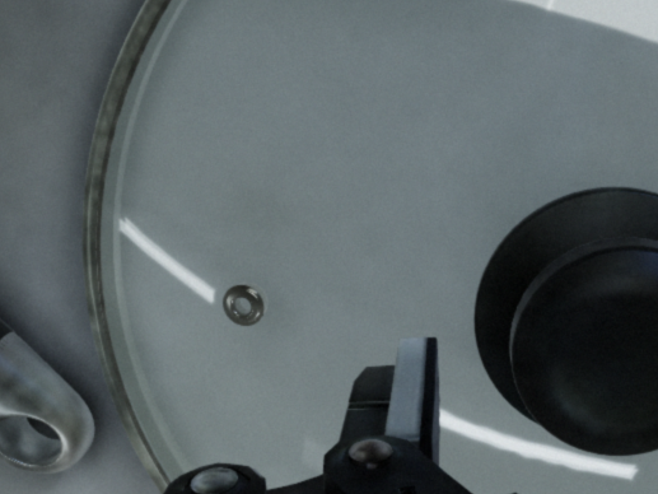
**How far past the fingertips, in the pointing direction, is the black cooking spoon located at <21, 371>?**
0.052 metres

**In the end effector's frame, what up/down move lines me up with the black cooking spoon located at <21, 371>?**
0.024 metres down

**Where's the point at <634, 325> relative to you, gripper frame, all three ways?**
0.002 metres to the right; 0.005 metres up; 0.009 metres forward

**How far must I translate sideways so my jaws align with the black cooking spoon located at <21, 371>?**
0.139 metres to the left

